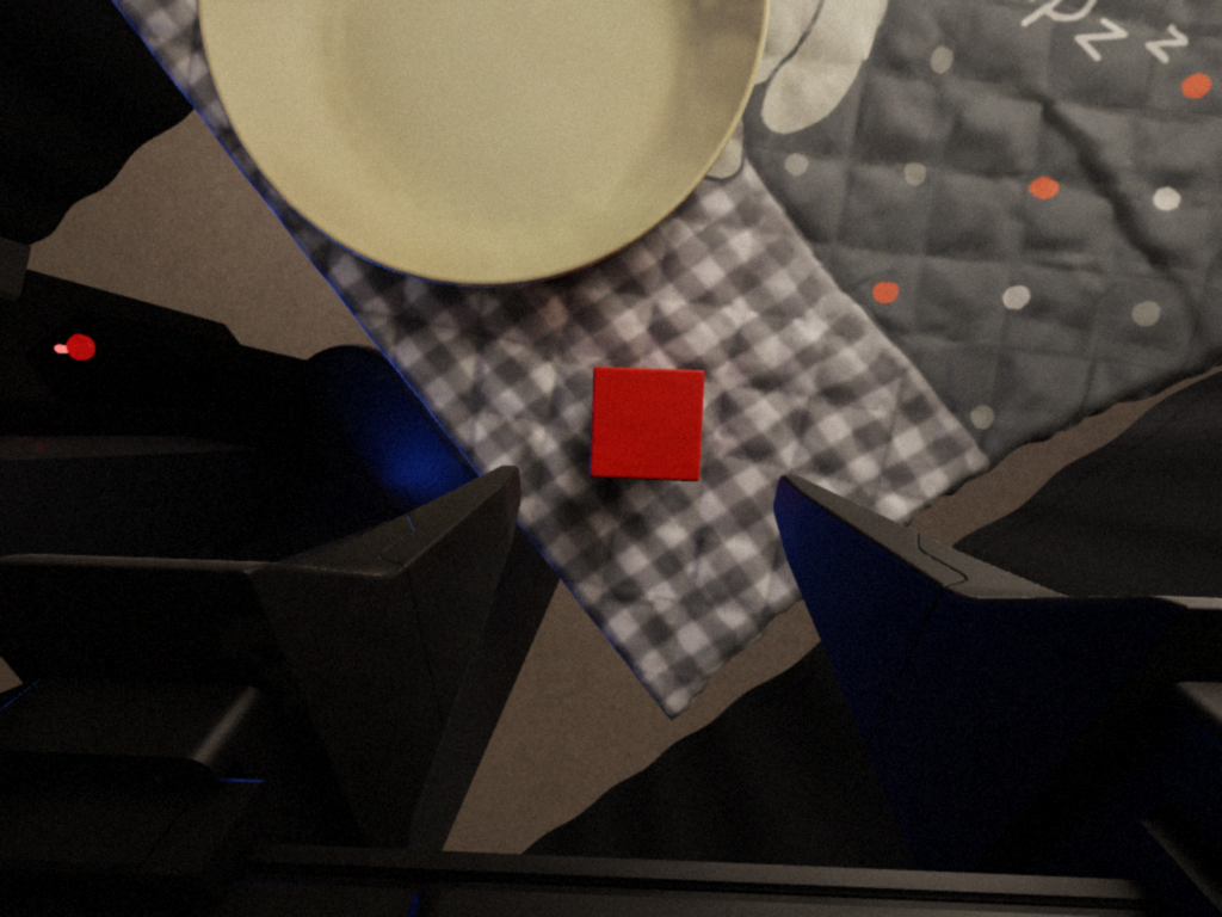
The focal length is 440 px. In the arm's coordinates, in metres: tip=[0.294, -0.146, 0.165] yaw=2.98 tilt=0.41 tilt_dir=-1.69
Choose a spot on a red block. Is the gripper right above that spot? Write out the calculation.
Red block: pixel (643, 407)
Spot straight below the gripper: (638, 468)
Gap right in the picture ≈ -0.002 m
Gap up in the picture ≈ 0.022 m
Picture right, in the arm's axes = (cos(yaw), sin(yaw)) = (cos(2.98), sin(2.98)) = (-0.987, 0.161)
Picture up, in the arm's axes = (-sin(yaw), cos(yaw)) = (-0.161, -0.987)
Move = gap right * picture right + gap up * picture up = -0.002 * (-0.987, 0.161) + 0.022 * (-0.161, -0.987) = (-0.002, -0.022) m
New position = tip + move = (0.294, -0.146) + (-0.002, -0.022) = (0.292, -0.168) m
Distance to move = sqrt((-0.002)^2 + (-0.022)^2) = 0.022 m
Lined up (within 0.02 m)? 0.022 >= 0.02, so no
